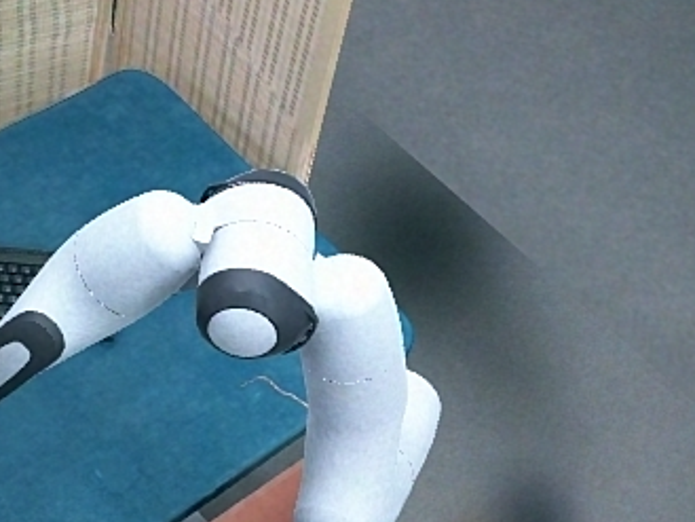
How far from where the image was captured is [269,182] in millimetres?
1506

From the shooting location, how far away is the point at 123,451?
204.8 cm

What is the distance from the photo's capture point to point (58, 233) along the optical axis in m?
2.267

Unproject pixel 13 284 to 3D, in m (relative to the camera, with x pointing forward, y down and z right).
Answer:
(2.167, 0.034, -0.489)

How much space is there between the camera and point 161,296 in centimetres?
148.7

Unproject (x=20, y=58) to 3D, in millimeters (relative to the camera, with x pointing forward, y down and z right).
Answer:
(2650, -362, -586)

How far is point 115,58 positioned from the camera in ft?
9.035

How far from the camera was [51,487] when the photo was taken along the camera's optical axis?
199.1cm

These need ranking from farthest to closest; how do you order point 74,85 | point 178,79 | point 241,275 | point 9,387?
point 74,85, point 178,79, point 9,387, point 241,275

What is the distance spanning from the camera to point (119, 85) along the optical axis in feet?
8.174

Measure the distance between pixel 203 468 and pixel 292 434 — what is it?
144 mm

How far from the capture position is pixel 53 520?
77.18 inches

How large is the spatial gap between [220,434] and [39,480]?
26.3 cm

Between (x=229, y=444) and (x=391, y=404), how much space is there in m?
0.573

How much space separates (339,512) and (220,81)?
1.095m

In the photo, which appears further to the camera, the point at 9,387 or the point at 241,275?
the point at 9,387

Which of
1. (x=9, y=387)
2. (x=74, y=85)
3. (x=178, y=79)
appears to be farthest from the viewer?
(x=74, y=85)

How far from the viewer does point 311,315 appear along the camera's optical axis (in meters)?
1.440

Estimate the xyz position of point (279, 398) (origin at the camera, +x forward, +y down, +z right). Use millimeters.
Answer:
(2155, 200, -99)

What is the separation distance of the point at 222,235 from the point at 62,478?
68.6 cm

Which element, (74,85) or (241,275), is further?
(74,85)

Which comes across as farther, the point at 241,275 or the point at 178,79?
the point at 178,79

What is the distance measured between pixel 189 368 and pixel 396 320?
69.9 cm
